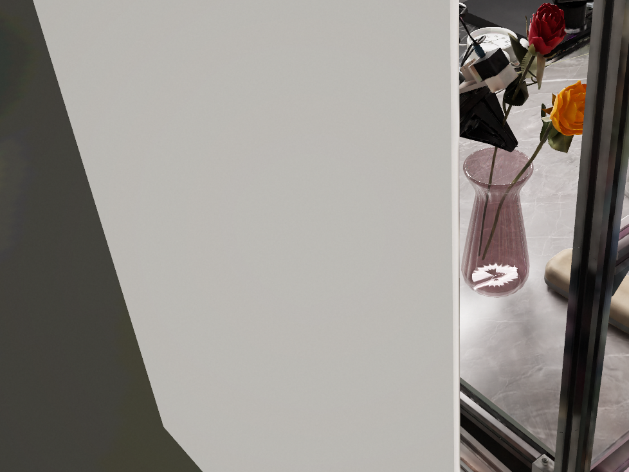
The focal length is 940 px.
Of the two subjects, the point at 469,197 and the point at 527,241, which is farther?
the point at 469,197

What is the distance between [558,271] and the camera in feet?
4.591

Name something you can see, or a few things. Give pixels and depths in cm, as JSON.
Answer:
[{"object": "red rose", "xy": [545, 24], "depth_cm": 108.9}, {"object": "yellow rose flower", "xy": [563, 130], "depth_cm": 107.5}]

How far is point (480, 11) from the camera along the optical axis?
2.123 metres

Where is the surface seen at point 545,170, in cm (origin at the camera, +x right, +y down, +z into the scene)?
(41.1, -11.6, 167.2)

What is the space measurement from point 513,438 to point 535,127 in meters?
0.740

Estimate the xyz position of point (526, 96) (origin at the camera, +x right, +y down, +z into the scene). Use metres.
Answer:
(0.268, -0.176, 1.186)

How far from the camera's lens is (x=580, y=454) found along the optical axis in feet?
3.451

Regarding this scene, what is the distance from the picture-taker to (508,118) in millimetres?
1817

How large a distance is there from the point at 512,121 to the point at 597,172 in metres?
1.004

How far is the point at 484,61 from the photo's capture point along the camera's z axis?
1.190 meters

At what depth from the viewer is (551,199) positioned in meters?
1.607

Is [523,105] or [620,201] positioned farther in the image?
[523,105]

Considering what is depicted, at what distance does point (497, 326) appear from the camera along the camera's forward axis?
1.383m

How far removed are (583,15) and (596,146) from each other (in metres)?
1.266

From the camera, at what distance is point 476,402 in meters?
1.303

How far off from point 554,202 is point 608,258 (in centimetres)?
72.8
